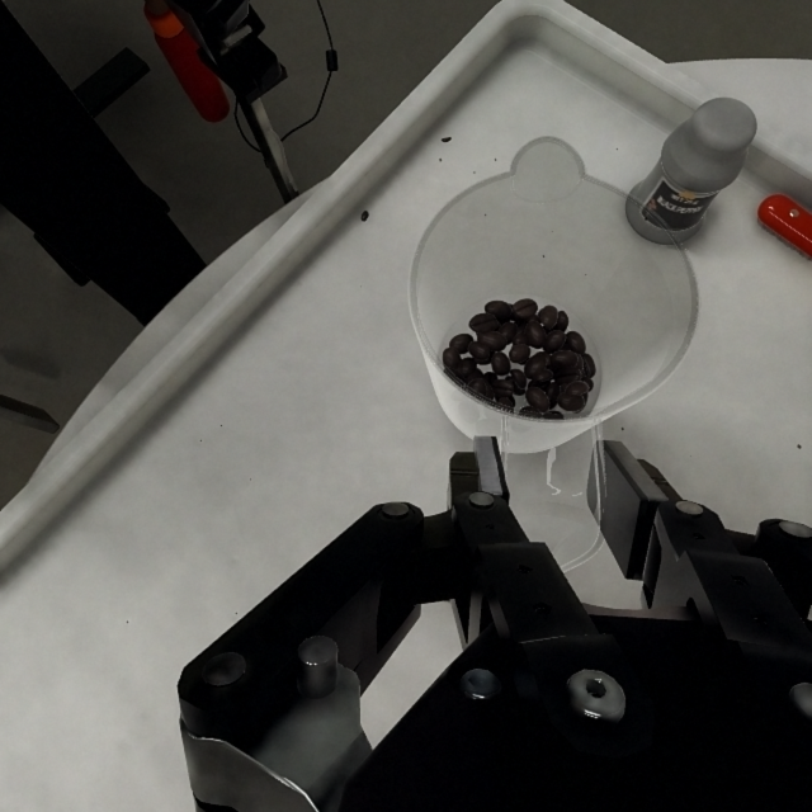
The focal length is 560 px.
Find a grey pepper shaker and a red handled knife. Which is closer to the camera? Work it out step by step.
Grey pepper shaker: pixel (711, 142), depth ≈ 25.2 cm
Red handled knife: pixel (797, 218), depth ≈ 30.4 cm
Comparison: 25.2 < 30.4
Closer: grey pepper shaker
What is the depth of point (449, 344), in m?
0.243
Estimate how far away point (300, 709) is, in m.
0.078
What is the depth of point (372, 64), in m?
1.254
